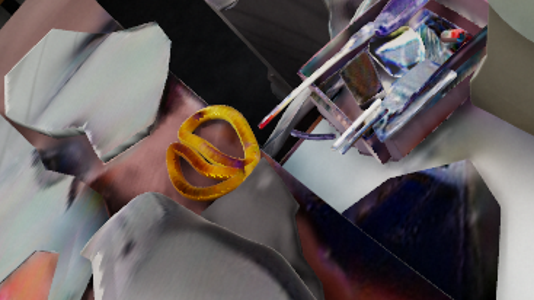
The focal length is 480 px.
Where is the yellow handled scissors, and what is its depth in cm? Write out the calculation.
Position in the image: (188, 146)
Opposite edges: (176, 189), (245, 119)
Apparent size = sqrt((245 - 176)**2 + (189 - 119)**2) = 98 px
Physical size ~ 8.4 cm
Distance from the camera = focal length * physical size / apparent size = 480 * 8.4 / 98 = 41.1 cm
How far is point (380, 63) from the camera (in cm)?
37.2
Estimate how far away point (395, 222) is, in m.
0.334
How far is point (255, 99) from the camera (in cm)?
153.1
